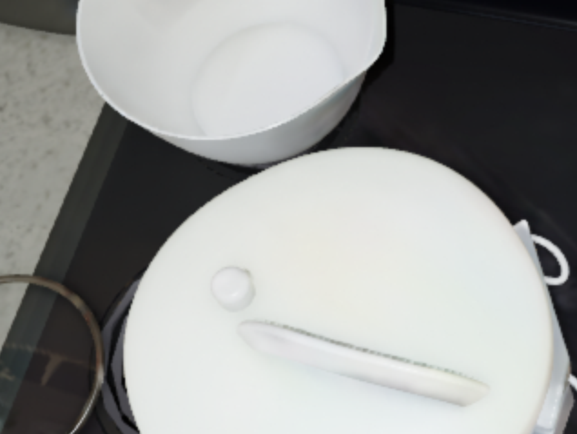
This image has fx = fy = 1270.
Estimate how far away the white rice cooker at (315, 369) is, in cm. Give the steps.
True size ≈ 27.1 cm
Edge pixels: (123, 367), (569, 373)
Size in pixels = √((569 − 123)² + (373 − 367)²) = 446 px
Distance from the camera = focal length × true size ÷ size in pixels = 1270 × 27.1 ÷ 446 = 77.2 cm
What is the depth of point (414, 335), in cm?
74.1
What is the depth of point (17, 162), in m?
1.193
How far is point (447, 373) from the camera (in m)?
0.709
